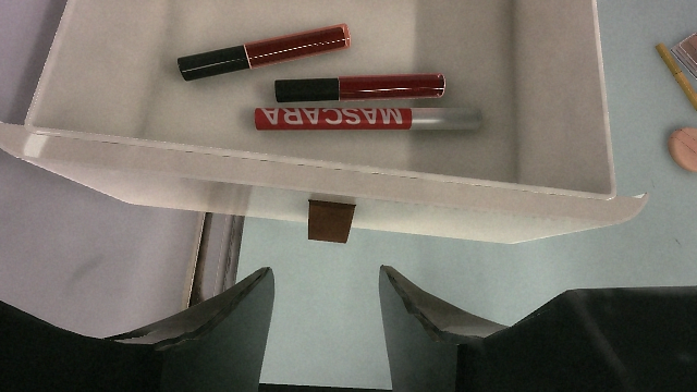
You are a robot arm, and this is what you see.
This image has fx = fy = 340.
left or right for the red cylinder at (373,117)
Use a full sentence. For alignment with the red cylinder at (373,117), the direction of travel is right.
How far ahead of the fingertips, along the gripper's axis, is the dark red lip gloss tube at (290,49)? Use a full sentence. In the gripper's forward direction, the gap from the tips to the dark red lip gloss tube at (290,49) measures 130 millimeters.
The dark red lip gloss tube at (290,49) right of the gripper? No
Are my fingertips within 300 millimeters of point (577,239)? No
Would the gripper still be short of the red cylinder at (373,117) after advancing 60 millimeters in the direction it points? Yes
